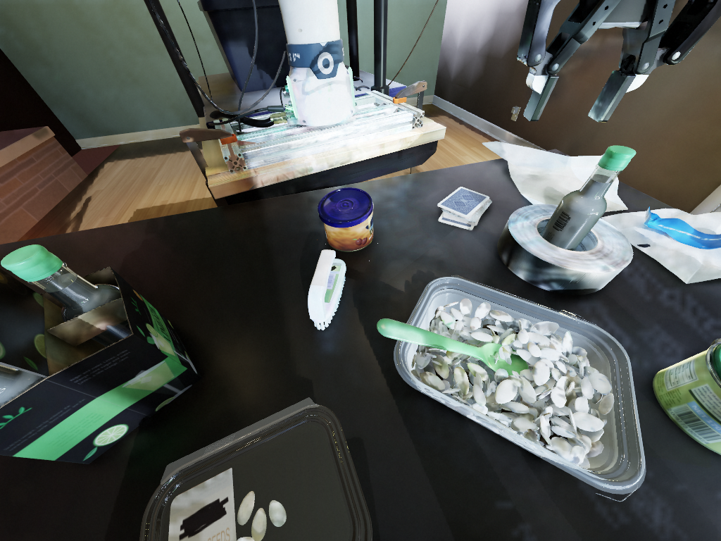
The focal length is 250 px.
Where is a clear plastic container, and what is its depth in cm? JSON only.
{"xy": [220, 473], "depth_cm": 22.7}
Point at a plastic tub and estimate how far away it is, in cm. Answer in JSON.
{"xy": [608, 356], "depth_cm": 22.9}
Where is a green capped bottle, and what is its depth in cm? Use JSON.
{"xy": [562, 227], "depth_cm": 33.8}
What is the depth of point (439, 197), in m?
0.53
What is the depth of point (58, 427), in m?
0.20
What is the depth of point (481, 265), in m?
0.39
